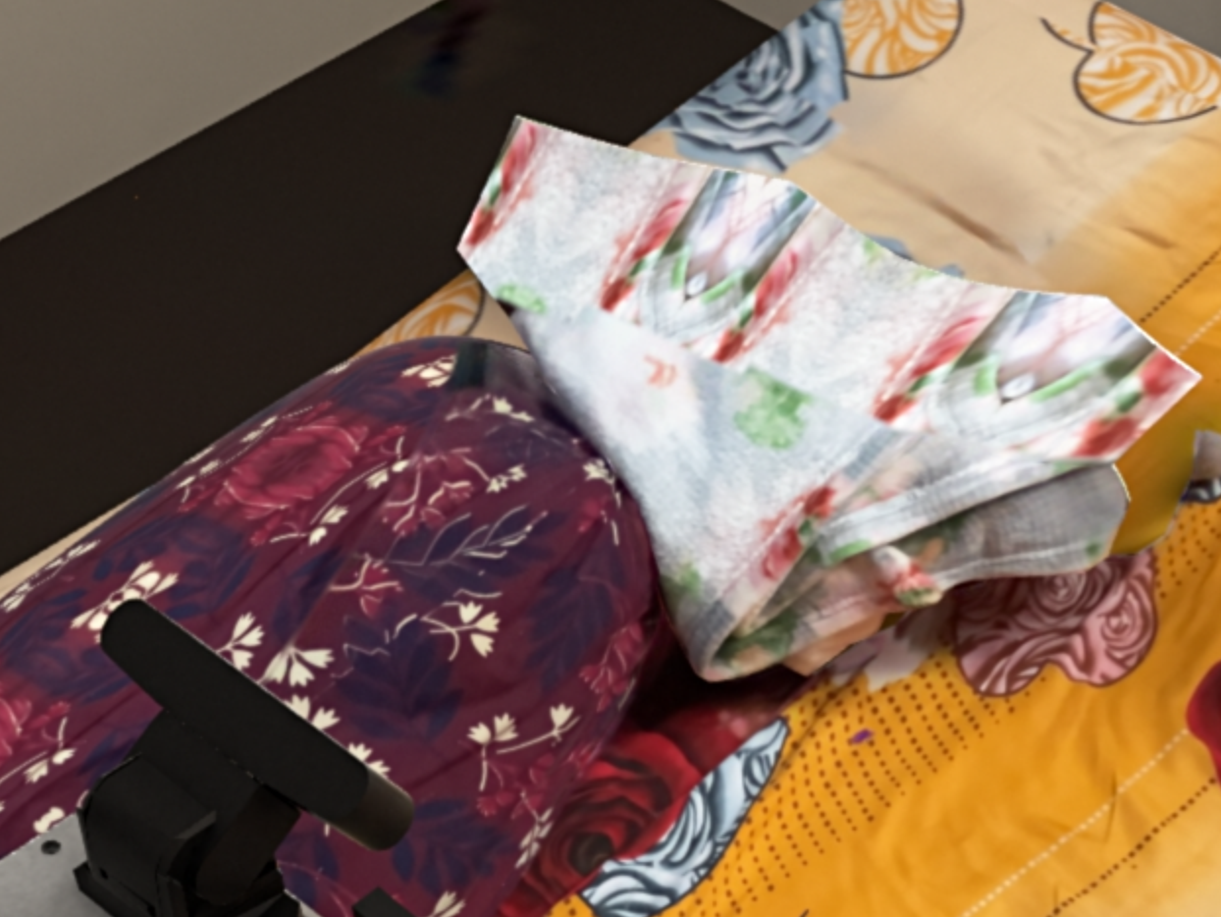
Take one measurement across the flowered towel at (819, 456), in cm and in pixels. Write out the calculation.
Real span ≈ 46.4 cm
Edge pixels: (528, 350), (1101, 560)
Span in the image = √((1101 − 528)² + (560 − 350)²) = 610 px
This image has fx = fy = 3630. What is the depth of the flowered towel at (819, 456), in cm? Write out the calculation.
Distance = focal length × real span ÷ span in the image = 3630 × 46.4 ÷ 610 = 276.1 cm
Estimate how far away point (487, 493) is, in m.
2.662
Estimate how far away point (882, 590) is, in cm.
269.7
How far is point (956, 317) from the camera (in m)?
2.726
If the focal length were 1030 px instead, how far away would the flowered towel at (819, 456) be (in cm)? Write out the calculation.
Distance = focal length × real span ÷ span in the image = 1030 × 46.4 ÷ 610 = 78.3 cm
